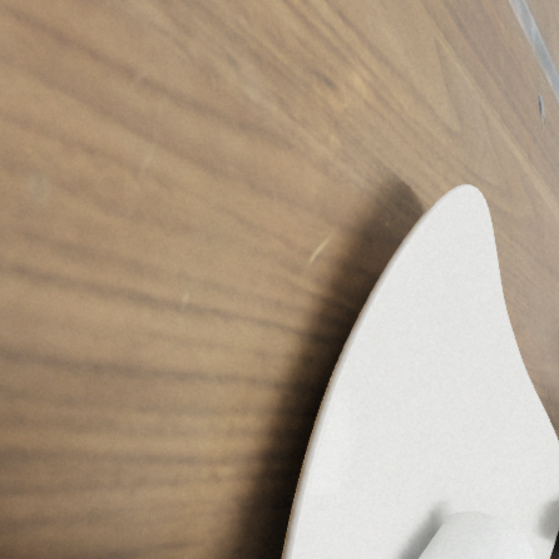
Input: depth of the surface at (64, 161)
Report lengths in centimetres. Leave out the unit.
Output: 13.6
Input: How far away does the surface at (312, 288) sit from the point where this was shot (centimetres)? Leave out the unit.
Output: 20.7
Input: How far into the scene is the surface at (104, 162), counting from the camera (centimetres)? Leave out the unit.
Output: 14.4
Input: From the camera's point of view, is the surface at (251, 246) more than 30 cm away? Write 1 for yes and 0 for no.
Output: 0
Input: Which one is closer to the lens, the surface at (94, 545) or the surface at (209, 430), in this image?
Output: surface at (94, 545)
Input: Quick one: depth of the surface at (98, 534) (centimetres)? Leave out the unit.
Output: 13.6
